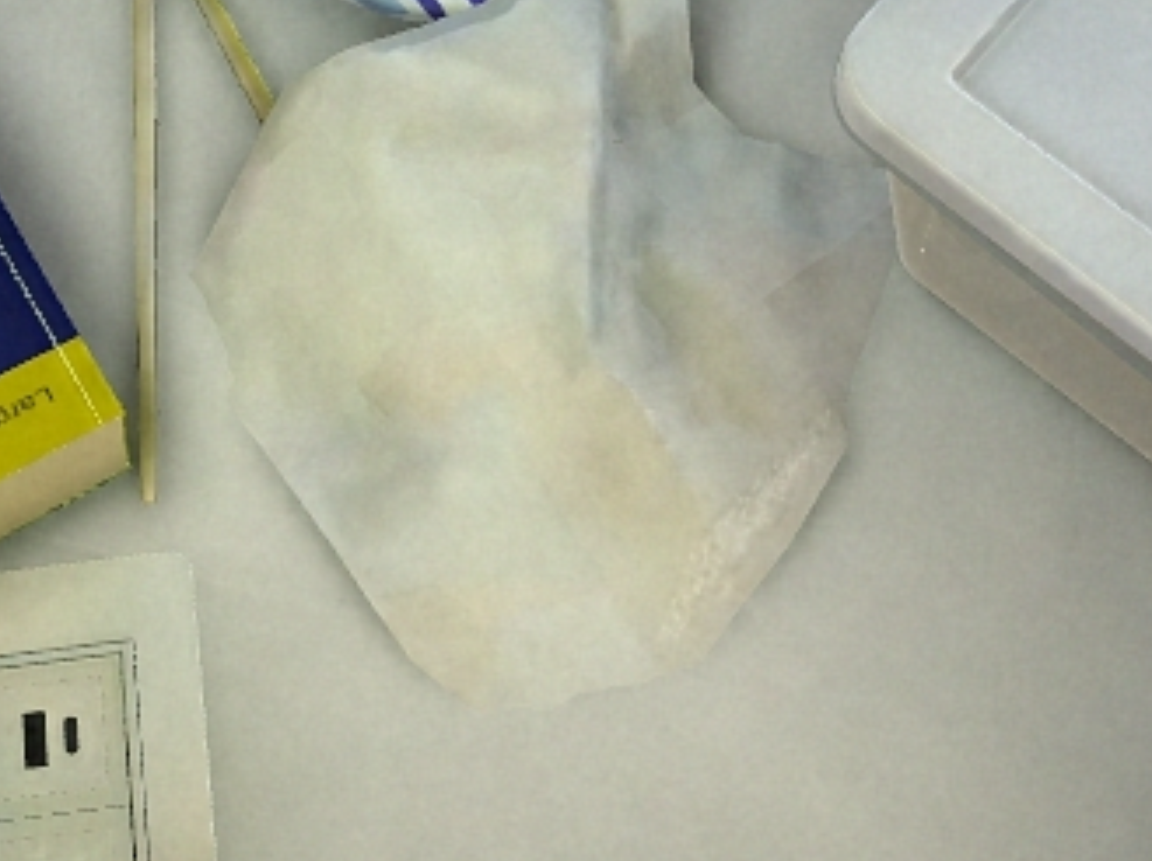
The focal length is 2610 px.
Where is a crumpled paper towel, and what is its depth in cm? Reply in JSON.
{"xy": [418, 309], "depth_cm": 68.5}
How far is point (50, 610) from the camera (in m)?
0.676
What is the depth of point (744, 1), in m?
0.752
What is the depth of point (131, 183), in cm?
73.0
